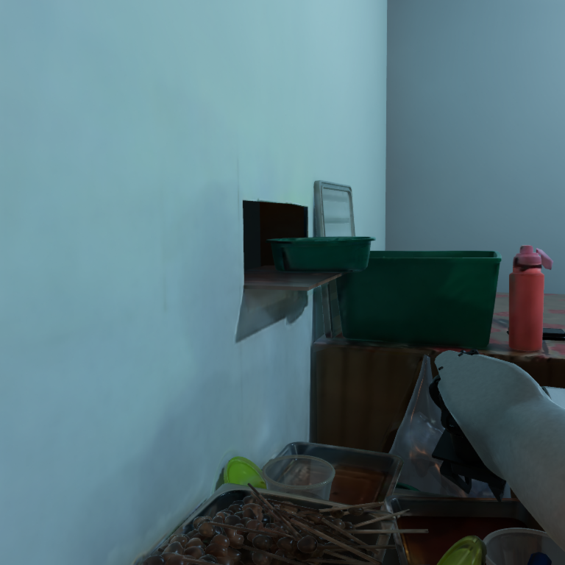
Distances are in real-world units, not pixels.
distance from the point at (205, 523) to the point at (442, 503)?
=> around 49.8 centimetres
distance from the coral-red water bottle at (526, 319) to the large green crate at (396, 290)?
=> around 34.9 centimetres
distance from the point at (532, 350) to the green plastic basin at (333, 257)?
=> around 61.4 centimetres
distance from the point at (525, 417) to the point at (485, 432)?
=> around 5.0 centimetres
